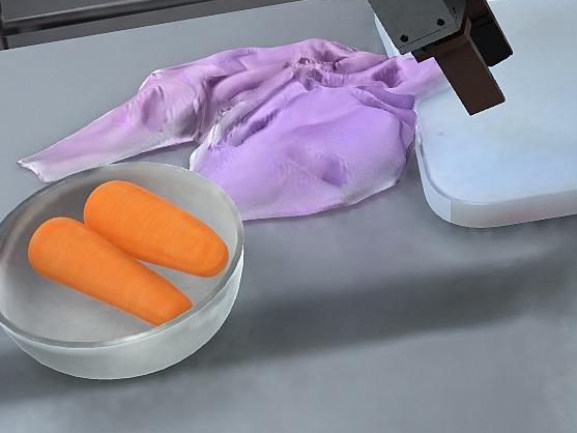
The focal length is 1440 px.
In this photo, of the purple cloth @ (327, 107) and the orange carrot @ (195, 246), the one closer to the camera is the orange carrot.
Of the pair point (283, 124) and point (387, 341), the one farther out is point (283, 124).
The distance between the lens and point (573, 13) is 126 cm.
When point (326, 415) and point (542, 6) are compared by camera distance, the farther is point (542, 6).
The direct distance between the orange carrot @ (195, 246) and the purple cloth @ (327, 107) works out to 24 cm.
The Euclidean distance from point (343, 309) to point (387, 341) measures 5 cm.
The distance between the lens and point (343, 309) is 104 cm.
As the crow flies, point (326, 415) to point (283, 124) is 29 cm.
